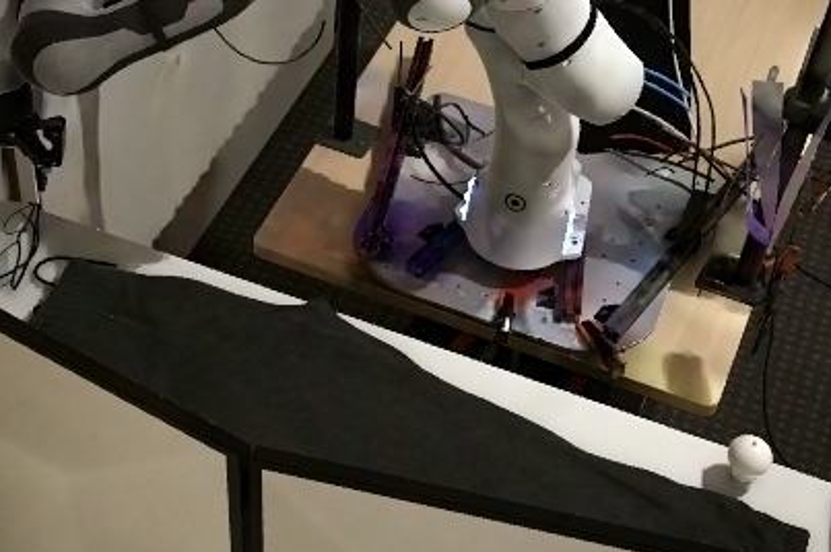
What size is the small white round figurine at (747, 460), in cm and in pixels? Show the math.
Actual span ≈ 4.8 cm
Edges: (727, 460), (772, 460)
Apparent span = 772 − 727 = 45 px
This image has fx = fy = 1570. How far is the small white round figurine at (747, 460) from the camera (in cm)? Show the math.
Depth = focal length × actual span / apparent span = 1570 × 4.8 / 45 = 167.5 cm
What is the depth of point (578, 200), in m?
2.256
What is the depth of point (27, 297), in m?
1.909
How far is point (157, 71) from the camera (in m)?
2.784
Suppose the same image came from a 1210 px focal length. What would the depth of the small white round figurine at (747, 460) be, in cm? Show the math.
Depth = focal length × actual span / apparent span = 1210 × 4.8 / 45 = 129.1 cm
